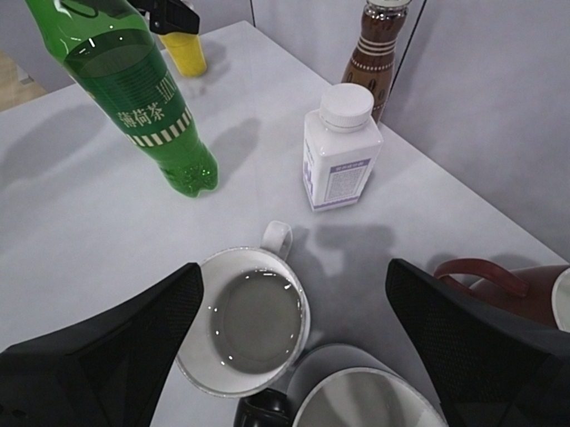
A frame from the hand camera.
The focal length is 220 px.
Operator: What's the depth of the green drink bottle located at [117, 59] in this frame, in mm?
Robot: 134 mm.
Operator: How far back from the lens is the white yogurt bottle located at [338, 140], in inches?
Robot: 6.8 in.
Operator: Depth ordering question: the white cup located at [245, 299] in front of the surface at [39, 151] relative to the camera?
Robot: Yes.
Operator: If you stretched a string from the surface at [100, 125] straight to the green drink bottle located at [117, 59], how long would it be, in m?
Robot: 0.296 m.
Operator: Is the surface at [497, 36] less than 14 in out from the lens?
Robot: Yes.
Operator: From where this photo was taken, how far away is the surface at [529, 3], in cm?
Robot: 16.1 cm.
